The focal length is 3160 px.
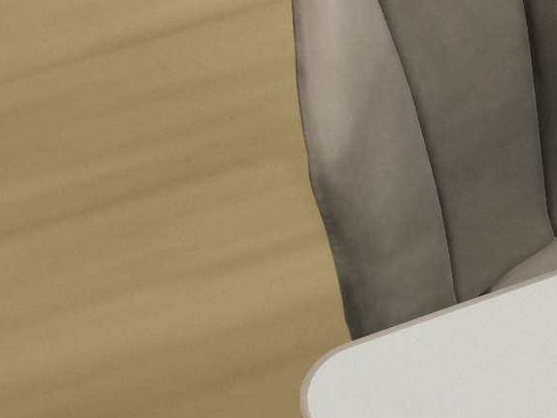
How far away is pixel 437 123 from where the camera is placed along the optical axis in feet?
7.514

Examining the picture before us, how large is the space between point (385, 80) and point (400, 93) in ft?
0.095

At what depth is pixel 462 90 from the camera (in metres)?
2.300

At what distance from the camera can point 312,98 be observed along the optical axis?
2156 millimetres

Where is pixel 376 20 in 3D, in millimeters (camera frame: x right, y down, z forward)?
(68, -132, 2200)

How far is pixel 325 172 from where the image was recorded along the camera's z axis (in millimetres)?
2160

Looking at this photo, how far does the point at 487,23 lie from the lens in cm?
229.5

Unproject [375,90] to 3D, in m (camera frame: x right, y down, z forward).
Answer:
(0.067, -0.083, 2.198)

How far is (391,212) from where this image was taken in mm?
2249

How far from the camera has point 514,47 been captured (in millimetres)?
2323

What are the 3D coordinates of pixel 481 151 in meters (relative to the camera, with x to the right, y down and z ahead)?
(0.151, -0.043, 2.346)

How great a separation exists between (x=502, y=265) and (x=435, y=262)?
102mm

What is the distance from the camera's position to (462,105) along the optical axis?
7.567 feet

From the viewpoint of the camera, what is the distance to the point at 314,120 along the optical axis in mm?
2155
